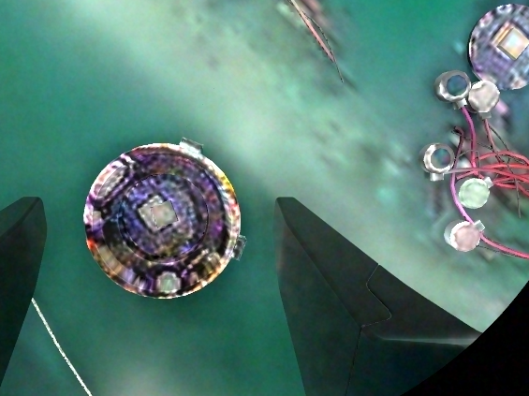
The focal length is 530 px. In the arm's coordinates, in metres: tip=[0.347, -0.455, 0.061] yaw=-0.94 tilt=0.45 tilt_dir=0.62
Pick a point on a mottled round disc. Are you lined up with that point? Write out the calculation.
Mottled round disc: at (504, 35)
Where the gripper would land: (161, 211)
Offset right in the picture ~ 0.086 m
Offset up in the picture ~ 0.045 m
Picture right, in the arm's axes = (cos(yaw), sin(yaw)) = (cos(-0.94), sin(-0.94)) = (0.590, -0.808)
Picture up, in the arm's axes = (-sin(yaw), cos(yaw)) = (0.808, 0.590)
Move = offset right * picture right + offset up * picture up = 0.086 * (0.590, -0.808) + 0.045 * (0.808, 0.590) = (0.087, -0.043) m
New position = tip + move = (0.347, -0.455) + (0.087, -0.043) = (0.434, -0.498) m
Length of the move = sqrt(0.087**2 + (-0.043)**2) = 0.097 m
Lined up (within 0.02 m)? 0.097 >= 0.02, so no
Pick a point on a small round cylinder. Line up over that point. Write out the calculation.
Small round cylinder: at (472, 189)
Where the gripper would land: (161, 211)
Offset right in the picture ~ 0.079 m
Offset up in the picture ~ 0.006 m
Picture right, in the arm's axes = (cos(yaw), sin(yaw)) = (cos(-0.94), sin(-0.94)) = (0.590, -0.808)
Picture up, in the arm's axes = (-sin(yaw), cos(yaw)) = (0.808, 0.590)
Move = offset right * picture right + offset up * picture up = 0.079 * (0.590, -0.808) + 0.006 * (0.808, 0.590) = (0.051, -0.060) m
New position = tip + move = (0.347, -0.455) + (0.051, -0.060) = (0.398, -0.515) m
Length of the move = sqrt(0.051**2 + (-0.060)**2) = 0.079 m
Lined up before moving (within 0.02 m)? 0.079 >= 0.02, so no
